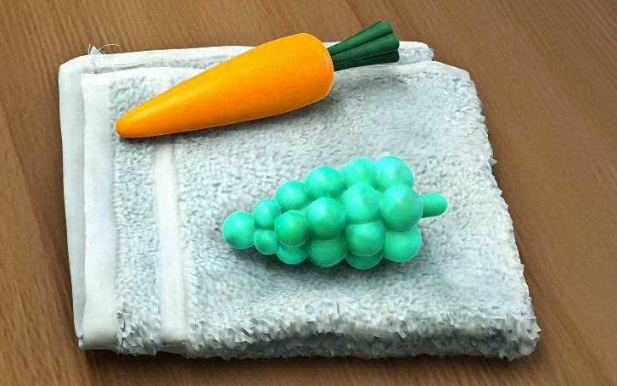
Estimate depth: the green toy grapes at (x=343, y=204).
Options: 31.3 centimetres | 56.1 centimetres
56.1 centimetres
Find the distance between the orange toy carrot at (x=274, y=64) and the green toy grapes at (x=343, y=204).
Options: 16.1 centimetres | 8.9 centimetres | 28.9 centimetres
8.9 centimetres
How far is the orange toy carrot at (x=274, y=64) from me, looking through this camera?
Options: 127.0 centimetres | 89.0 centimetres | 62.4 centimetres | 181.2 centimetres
62.4 centimetres
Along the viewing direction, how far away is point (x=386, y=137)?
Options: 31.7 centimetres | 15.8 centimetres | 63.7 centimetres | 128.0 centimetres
63.7 centimetres
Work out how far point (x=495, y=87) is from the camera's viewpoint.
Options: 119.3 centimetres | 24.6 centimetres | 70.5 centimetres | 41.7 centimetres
70.5 centimetres
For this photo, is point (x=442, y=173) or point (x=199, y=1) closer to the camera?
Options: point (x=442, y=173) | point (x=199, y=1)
point (x=442, y=173)
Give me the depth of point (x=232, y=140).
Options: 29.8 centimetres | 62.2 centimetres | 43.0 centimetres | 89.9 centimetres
62.2 centimetres
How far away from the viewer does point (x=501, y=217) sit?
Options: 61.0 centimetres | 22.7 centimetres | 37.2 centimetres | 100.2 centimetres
61.0 centimetres
